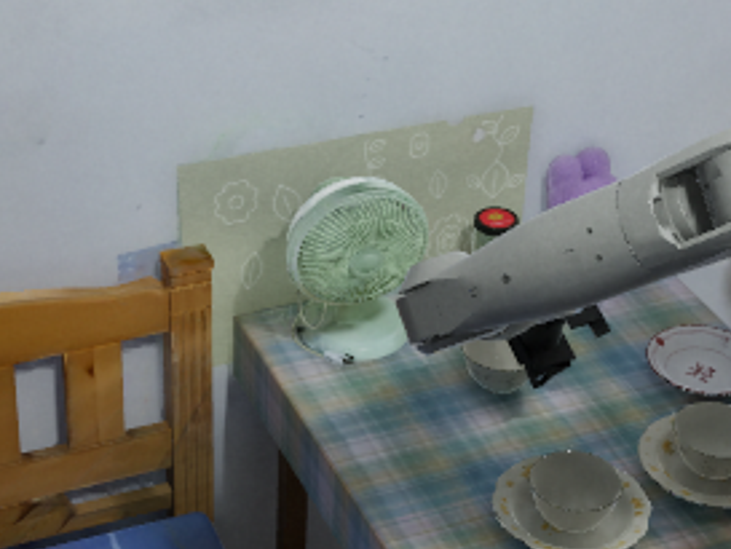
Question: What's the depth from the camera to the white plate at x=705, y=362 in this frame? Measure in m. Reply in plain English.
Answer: 2.93 m from the camera.

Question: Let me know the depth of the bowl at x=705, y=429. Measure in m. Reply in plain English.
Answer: It's about 2.73 m away.

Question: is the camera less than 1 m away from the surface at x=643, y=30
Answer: No

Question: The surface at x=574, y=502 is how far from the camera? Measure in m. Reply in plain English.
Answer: 2.61 m or so.

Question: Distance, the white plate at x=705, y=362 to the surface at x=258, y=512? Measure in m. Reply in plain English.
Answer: It comes to 0.85 m.

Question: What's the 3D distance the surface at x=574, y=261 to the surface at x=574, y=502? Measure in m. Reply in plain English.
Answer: Around 0.77 m, point to point.

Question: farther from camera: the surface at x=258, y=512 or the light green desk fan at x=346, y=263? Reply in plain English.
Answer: The surface at x=258, y=512 is the farther one.

